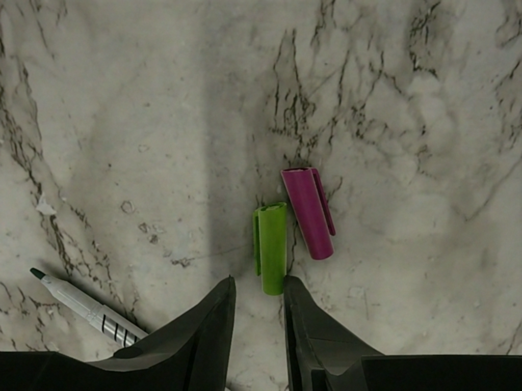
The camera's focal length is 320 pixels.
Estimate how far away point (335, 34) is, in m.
0.124
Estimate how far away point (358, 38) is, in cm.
12.4
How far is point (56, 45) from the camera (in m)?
0.127
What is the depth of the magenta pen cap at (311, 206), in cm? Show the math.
True span ≈ 4.1 cm
Edges: (298, 168), (328, 257)
Apparent span = √((328 − 298)² + (257 − 168)²) = 94 px
Depth = focal length × true span / apparent span = 320 × 4.1 / 94 = 14.0 cm
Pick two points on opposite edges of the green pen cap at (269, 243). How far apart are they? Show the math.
True span ≈ 4.1 cm
Edges: (269, 205), (269, 295)
Apparent span = 295 − 205 = 90 px
